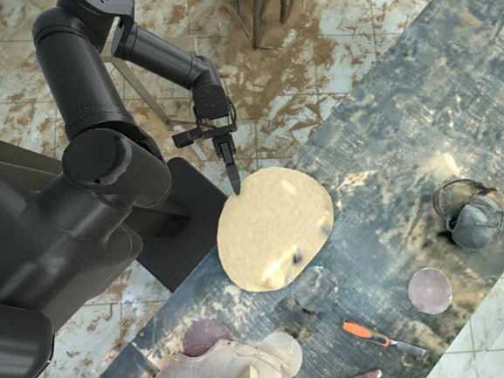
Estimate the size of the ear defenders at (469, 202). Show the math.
True size ≈ 17.0 cm
Opposite edges: (454, 179), (491, 235)
Size in pixels = √((491 − 454)² + (235 − 179)²) = 67 px
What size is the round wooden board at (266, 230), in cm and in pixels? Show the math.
True size ≈ 35.2 cm
Opposite edges: (227, 275), (313, 179)
Size in pixels = √((313 − 227)² + (275 − 179)²) = 129 px
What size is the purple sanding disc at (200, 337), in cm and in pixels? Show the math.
True size ≈ 11.8 cm
Opposite edges: (183, 346), (224, 325)
Size in pixels = √((224 − 183)² + (346 − 325)²) = 46 px
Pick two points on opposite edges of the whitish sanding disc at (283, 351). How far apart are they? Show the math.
True size ≈ 11.8 cm
Opposite edges: (267, 336), (300, 366)
Size in pixels = √((300 − 267)² + (366 − 336)²) = 45 px
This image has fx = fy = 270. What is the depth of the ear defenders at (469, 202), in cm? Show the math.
Distance from the camera = focal length × true size ÷ size in pixels = 270 × 17.0 ÷ 67 = 68.5 cm
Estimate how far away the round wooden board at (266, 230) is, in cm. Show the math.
Distance from the camera = focal length × true size ÷ size in pixels = 270 × 35.2 ÷ 129 = 73.7 cm
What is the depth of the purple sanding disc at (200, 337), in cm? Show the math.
Distance from the camera = focal length × true size ÷ size in pixels = 270 × 11.8 ÷ 46 = 69.3 cm
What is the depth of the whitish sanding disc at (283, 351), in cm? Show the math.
Distance from the camera = focal length × true size ÷ size in pixels = 270 × 11.8 ÷ 45 = 70.8 cm
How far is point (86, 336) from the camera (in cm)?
168.4
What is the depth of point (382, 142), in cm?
80.4
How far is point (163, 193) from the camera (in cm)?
44.7
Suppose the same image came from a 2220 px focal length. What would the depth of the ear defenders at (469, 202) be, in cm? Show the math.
Distance from the camera = focal length × true size ÷ size in pixels = 2220 × 17.0 ÷ 67 = 563.3 cm
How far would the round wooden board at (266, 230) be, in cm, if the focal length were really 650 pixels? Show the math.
Distance from the camera = focal length × true size ÷ size in pixels = 650 × 35.2 ÷ 129 = 177.4 cm
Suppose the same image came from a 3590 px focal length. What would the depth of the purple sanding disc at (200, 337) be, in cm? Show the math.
Distance from the camera = focal length × true size ÷ size in pixels = 3590 × 11.8 ÷ 46 = 920.9 cm
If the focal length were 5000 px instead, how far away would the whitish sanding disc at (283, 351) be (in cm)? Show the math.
Distance from the camera = focal length × true size ÷ size in pixels = 5000 × 11.8 ÷ 45 = 1311.1 cm
